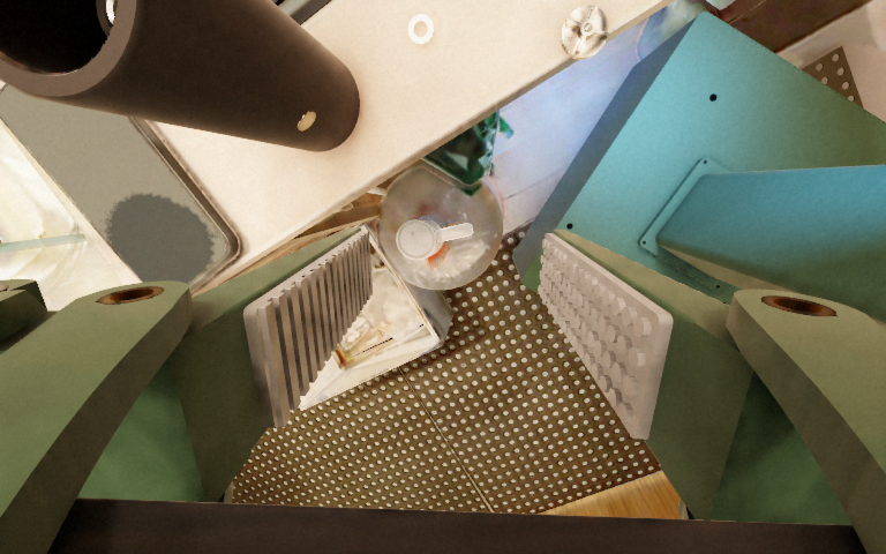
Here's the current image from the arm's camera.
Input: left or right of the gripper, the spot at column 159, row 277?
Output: left
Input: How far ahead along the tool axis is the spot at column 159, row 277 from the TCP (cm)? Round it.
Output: 9 cm
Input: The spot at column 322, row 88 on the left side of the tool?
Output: yep
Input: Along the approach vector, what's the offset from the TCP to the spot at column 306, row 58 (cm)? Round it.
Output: 3 cm
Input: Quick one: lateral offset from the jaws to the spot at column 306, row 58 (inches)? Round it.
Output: left by 2 in
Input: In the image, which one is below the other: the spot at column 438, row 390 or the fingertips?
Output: the spot at column 438, row 390
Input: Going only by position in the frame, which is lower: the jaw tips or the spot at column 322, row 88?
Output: the jaw tips
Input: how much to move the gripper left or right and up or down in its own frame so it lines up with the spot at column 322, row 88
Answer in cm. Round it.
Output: left by 6 cm, up by 6 cm
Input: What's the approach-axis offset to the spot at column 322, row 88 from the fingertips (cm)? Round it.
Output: 5 cm
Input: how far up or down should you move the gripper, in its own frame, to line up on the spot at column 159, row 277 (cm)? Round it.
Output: down by 4 cm
